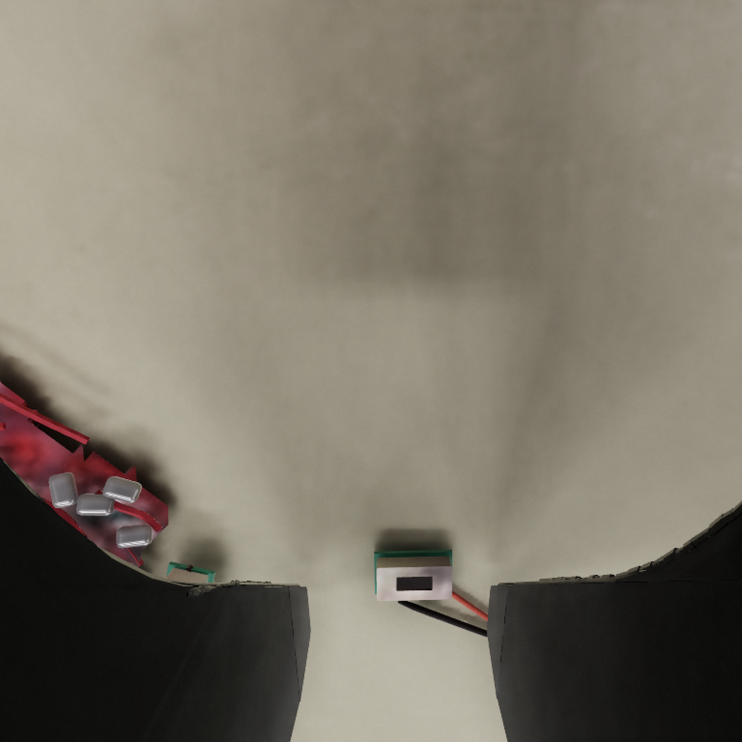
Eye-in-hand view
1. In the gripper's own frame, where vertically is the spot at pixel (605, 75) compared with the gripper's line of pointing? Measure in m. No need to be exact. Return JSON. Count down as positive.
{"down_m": -0.09}
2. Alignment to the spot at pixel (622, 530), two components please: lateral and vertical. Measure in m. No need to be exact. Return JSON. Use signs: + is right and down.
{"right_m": 0.05, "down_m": 0.00}
